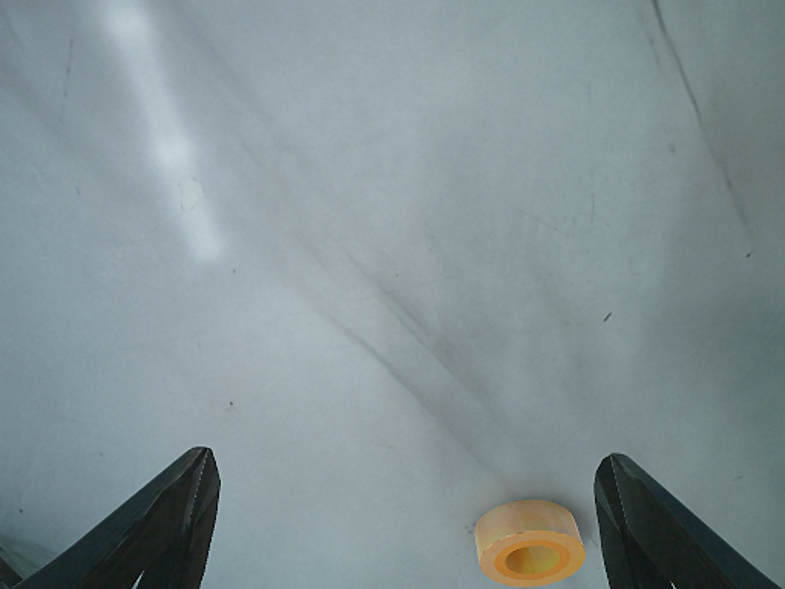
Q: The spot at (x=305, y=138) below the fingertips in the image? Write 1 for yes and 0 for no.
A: 0
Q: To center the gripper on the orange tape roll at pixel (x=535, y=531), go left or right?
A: right
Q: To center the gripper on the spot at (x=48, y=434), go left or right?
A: left
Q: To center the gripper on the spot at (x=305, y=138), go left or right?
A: left
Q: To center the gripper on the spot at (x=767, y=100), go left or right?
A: right
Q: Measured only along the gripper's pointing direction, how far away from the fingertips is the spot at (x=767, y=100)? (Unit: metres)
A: 0.071
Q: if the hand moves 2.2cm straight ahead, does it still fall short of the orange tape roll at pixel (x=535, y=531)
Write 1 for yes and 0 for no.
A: 1
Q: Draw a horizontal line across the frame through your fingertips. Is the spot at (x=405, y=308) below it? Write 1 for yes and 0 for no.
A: 0
